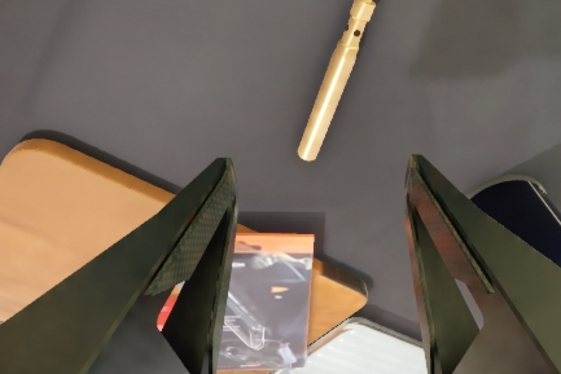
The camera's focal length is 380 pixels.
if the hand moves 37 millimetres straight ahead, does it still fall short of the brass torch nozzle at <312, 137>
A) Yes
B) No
A)
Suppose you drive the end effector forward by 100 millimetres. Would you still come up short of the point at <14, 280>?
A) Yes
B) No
B)
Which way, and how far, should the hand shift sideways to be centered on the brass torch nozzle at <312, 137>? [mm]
6 millimetres to the left.
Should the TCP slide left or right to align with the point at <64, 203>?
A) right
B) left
B)
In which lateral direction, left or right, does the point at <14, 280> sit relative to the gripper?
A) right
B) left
B)
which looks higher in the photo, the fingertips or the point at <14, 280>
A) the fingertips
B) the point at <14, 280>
A)
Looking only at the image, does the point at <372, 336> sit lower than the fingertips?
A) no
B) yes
B)
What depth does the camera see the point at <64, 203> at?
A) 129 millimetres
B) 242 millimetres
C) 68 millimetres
B)
